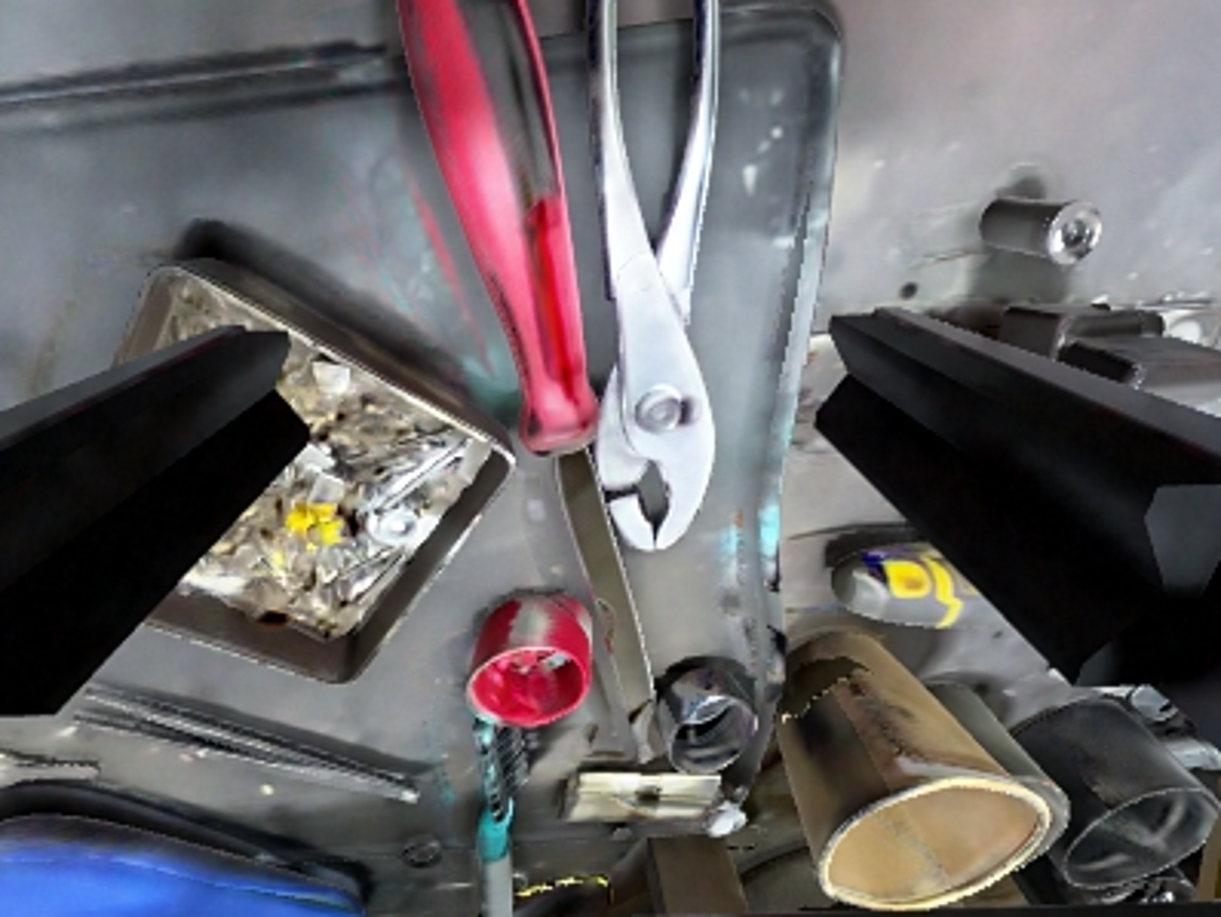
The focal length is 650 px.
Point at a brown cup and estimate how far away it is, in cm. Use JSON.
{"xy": [915, 811], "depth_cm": 24.9}
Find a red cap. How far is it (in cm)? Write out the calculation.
Position in the image: (532, 694)
Edge pixels: (527, 594), (527, 726)
Span in pixels = 726 - 594 = 132 px
Actual span ~ 4.7 cm
Depth = focal length * actual span / span in pixels = 650 * 4.7 / 132 = 23.1 cm
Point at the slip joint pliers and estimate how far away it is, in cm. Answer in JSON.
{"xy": [645, 280], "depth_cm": 17.1}
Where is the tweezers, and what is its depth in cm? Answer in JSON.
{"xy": [280, 759], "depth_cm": 25.0}
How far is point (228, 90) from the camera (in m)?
0.147
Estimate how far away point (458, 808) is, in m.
0.286
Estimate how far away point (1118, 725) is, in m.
0.289
